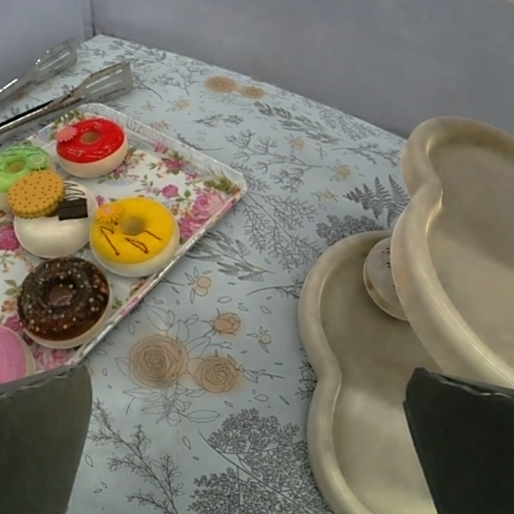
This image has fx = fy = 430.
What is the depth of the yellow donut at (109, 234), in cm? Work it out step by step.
Actual span ≈ 6.7 cm
Opposite edges: (89, 236), (179, 236)
Apparent span = 179 - 89 = 90 px
Depth = focal length * actual span / apparent span = 430 * 6.7 / 90 = 32.0 cm
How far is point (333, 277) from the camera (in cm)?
32.9
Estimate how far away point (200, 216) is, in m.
0.36
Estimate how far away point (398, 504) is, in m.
0.23
